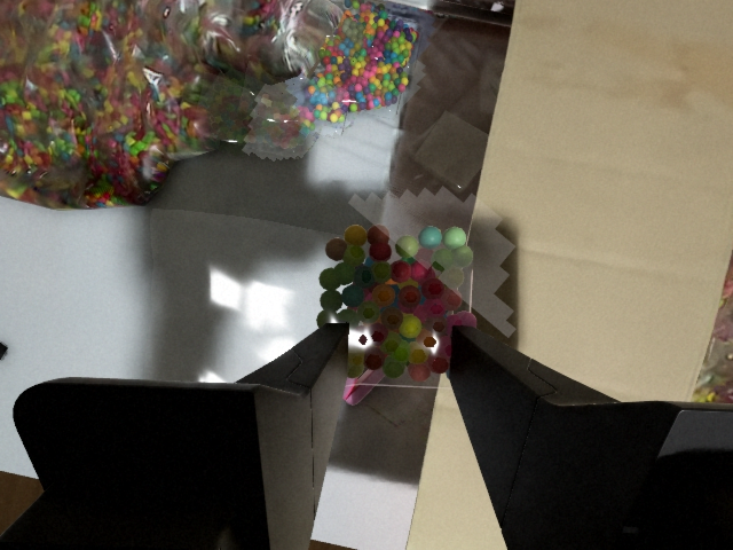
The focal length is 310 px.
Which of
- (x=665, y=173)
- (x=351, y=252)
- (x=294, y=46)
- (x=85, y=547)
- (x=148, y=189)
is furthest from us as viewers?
(x=148, y=189)

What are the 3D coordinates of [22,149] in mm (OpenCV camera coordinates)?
(-327, -119, 291)

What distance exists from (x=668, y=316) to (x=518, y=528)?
15.5 centimetres

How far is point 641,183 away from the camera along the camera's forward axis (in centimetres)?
15.5

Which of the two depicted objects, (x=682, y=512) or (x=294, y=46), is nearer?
(x=682, y=512)

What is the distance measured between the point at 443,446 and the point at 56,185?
40.7 cm

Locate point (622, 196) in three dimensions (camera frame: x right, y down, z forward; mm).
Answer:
(130, -40, 155)

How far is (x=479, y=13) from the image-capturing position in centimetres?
27.9

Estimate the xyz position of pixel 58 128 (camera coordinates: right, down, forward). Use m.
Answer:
(-0.288, -0.137, 0.287)

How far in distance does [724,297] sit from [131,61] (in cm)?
53.7

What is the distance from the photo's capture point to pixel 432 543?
0.16 m

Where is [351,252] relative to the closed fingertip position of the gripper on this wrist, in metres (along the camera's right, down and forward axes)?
(-0.014, -0.027, -0.012)

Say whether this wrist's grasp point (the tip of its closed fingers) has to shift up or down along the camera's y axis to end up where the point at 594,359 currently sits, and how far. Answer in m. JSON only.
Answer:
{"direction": "down", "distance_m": 0.023}

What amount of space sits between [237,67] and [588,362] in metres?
0.36

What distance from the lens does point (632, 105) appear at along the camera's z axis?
0.15 m

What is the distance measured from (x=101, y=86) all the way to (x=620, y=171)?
413mm

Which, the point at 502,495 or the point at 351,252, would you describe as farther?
the point at 351,252

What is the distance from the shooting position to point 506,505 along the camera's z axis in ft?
0.22

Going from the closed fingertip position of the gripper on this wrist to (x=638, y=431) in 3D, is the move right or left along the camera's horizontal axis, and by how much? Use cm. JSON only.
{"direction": "right", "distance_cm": 2.5}

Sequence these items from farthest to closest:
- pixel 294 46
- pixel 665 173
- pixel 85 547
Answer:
pixel 294 46 → pixel 665 173 → pixel 85 547

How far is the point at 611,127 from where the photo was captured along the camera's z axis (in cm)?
15.5

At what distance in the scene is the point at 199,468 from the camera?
0.04 meters

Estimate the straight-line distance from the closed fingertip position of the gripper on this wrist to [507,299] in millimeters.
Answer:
78

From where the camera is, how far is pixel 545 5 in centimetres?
15.5

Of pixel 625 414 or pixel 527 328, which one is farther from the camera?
pixel 527 328

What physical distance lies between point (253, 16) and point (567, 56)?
27.2cm

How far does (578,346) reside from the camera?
0.16 m
